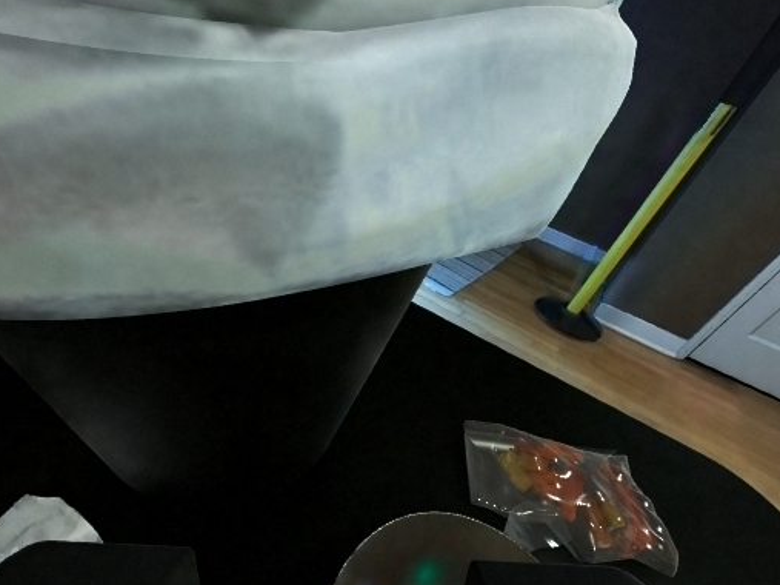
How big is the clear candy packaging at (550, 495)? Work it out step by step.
True size ≈ 12.7 cm
Edges: (468, 477), (661, 521)
Size in the image = √((661 - 468)² + (521 - 477)²) = 198 px
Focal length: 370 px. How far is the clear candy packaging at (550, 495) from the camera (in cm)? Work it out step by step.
Distance = focal length × true size / size in the image = 370 × 12.7 / 198 = 23.7 cm
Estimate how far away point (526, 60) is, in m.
0.063
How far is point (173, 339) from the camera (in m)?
0.101
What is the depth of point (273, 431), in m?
0.162
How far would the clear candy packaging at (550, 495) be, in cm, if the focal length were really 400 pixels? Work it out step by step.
Distance = focal length × true size / size in the image = 400 × 12.7 / 198 = 25.7 cm
